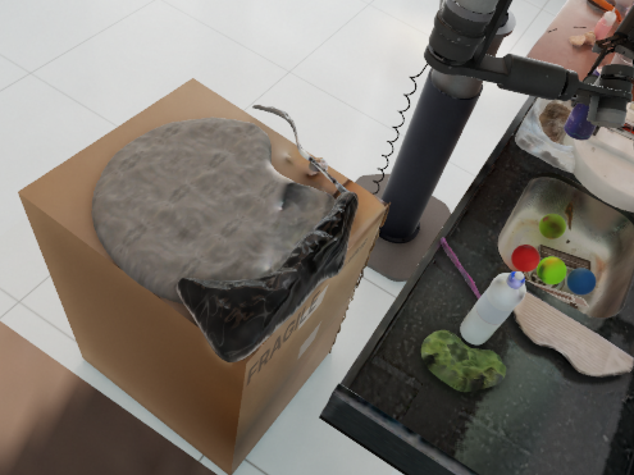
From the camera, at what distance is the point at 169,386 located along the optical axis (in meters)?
1.56

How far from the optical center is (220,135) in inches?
55.84

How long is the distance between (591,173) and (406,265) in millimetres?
976

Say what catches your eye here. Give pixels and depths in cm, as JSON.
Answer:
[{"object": "black plastic sack", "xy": [270, 297], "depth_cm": 112.1}, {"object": "beige curved block", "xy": [577, 343], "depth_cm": 119.3}, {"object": "white plastic bag", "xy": [528, 138], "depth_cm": 152.8}]

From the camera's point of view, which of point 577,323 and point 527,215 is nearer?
point 577,323

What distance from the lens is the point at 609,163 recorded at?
1483 millimetres

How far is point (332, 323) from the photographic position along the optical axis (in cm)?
176.7

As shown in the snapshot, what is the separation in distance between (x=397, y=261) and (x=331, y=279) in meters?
1.02

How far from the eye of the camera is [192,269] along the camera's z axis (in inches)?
46.74

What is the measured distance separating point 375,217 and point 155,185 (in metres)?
0.50

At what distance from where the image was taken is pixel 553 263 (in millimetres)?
1456

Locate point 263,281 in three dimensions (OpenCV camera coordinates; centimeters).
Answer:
(-10.4, 8.4, 114.8)

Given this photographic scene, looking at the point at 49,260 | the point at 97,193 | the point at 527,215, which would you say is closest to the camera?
the point at 97,193

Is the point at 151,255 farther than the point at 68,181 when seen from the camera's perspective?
No

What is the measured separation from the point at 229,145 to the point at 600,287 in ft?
3.30

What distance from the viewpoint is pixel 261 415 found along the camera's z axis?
1.64 metres

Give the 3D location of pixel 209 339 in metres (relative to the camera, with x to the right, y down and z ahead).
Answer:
(-0.199, 0.190, 1.102)

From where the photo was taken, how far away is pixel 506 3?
89.6 cm
